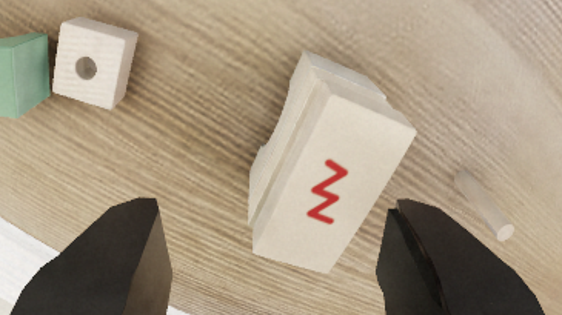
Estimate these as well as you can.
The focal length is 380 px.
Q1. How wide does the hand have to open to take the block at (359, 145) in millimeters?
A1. 32

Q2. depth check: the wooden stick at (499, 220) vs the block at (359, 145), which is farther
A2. wooden stick

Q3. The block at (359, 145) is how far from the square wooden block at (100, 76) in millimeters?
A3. 102

